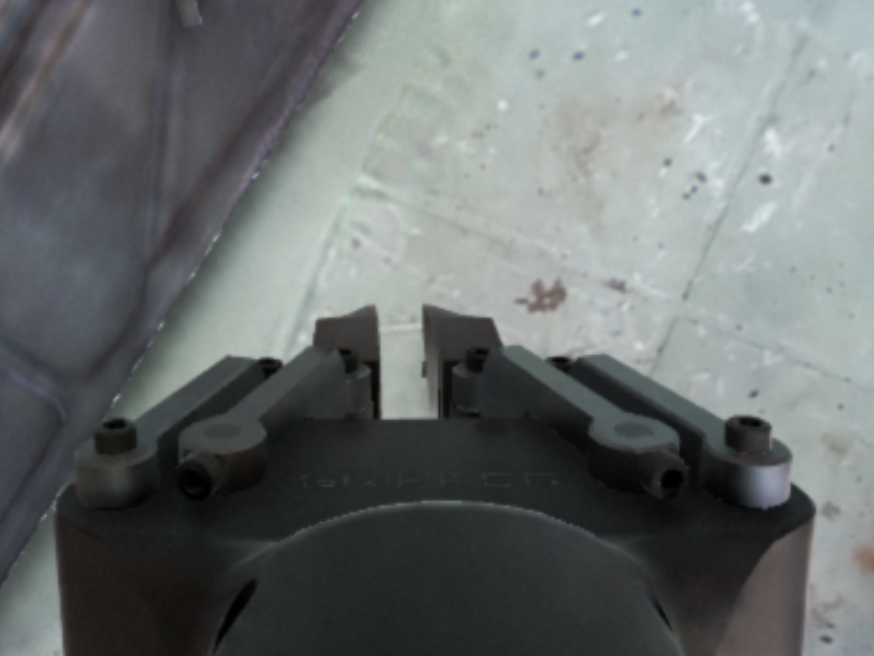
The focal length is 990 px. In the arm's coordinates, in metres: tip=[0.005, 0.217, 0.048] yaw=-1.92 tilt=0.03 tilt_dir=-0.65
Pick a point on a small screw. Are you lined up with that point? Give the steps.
Small screw: pixel (191, 8)
Where the gripper would land: (393, 284)
Error right in the picture ≈ -0.051 m
Error up in the picture ≈ 0.074 m
Picture right, in the arm's axes = (cos(yaw), sin(yaw)) = (cos(-1.92), sin(-1.92)) = (-0.342, -0.940)
Picture up, in the arm's axes = (-sin(yaw), cos(yaw)) = (0.940, -0.342)
Move = error right × picture right + error up × picture up = -0.051 × (-0.342, -0.940) + 0.074 × (0.940, -0.342) = (0.087, 0.023) m
Goal = tip + move = (0.005, 0.217) + (0.087, 0.023) = (0.092, 0.240) m
Distance to move = √(0.087² + 0.023²) = 0.090 m
Lined up (within 0.02 m)? 0.090 ≥ 0.02, so no
